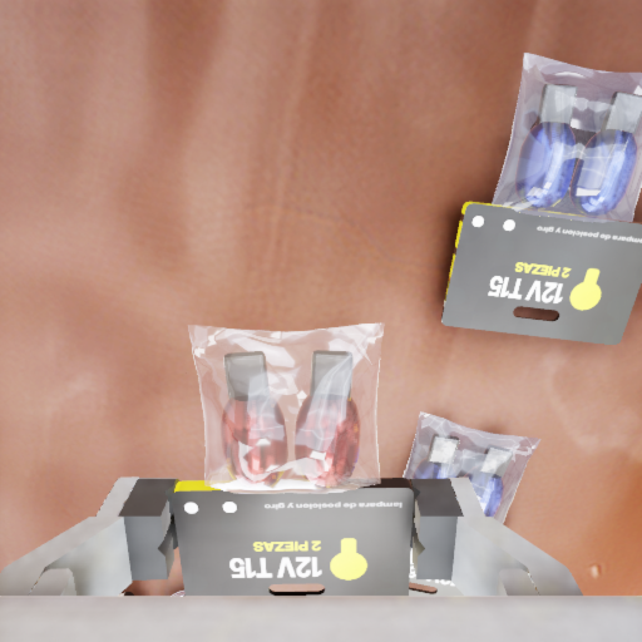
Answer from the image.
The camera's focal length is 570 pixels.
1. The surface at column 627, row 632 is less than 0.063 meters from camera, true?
No
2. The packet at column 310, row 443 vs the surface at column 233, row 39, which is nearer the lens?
the packet at column 310, row 443
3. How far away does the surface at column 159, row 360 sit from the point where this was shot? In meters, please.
The camera is 0.195 meters from the surface at column 159, row 360.
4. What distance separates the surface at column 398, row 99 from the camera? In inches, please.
The depth is 6.5 inches.
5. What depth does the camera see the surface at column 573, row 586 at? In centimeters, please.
I'd say 10.4 centimeters.
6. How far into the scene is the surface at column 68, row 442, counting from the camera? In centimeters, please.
Looks like 20.7 centimeters.
